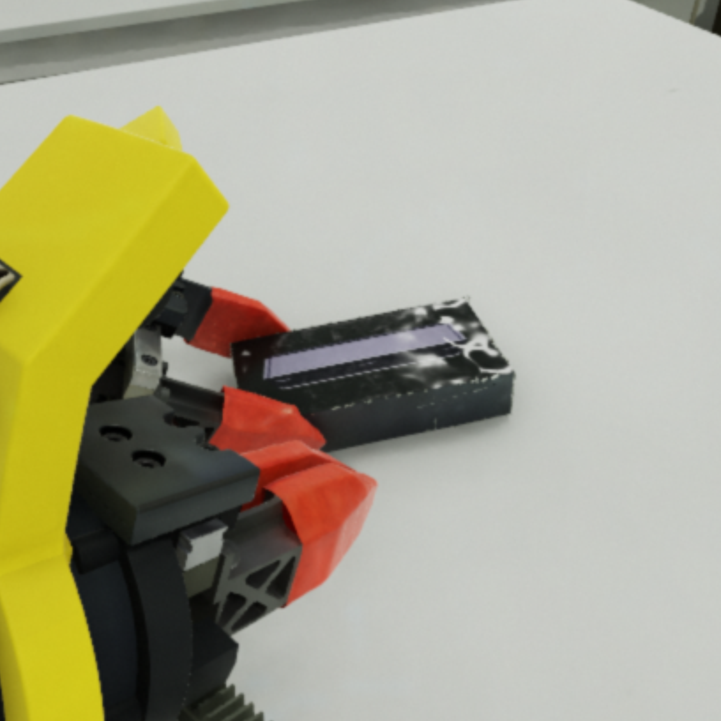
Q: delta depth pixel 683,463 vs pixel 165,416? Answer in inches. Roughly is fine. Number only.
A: 6
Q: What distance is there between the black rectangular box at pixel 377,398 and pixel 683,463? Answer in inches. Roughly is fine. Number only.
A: 5
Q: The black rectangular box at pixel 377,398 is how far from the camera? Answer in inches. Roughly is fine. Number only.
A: 11
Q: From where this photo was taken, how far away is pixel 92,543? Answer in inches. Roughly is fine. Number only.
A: 4
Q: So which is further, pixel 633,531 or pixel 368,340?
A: pixel 368,340
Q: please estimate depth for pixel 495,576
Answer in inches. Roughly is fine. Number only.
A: 10
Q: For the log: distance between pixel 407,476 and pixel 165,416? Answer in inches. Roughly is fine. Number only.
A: 6
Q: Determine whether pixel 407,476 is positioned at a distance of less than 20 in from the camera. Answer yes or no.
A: yes
